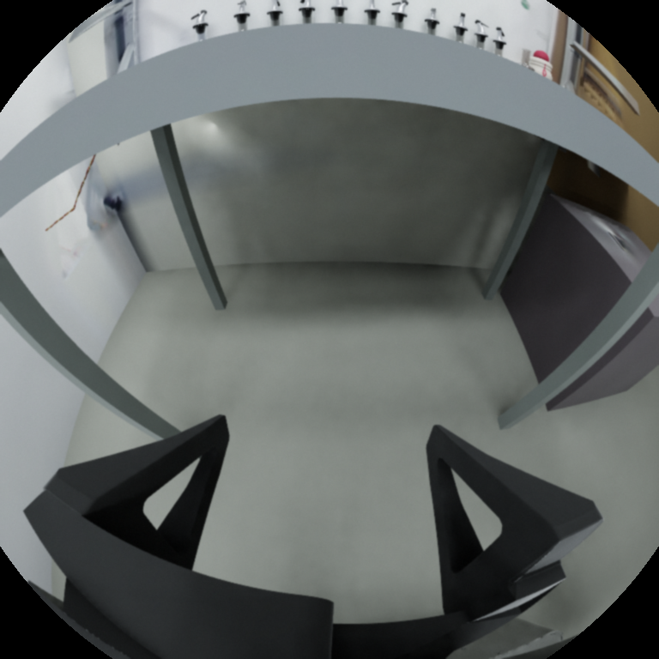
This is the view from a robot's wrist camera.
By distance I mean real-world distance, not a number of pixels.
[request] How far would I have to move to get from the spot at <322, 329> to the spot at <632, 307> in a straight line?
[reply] Somewhere around 85.2 cm.
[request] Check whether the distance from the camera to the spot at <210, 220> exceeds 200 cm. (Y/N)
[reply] N
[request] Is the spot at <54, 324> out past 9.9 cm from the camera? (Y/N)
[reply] Y
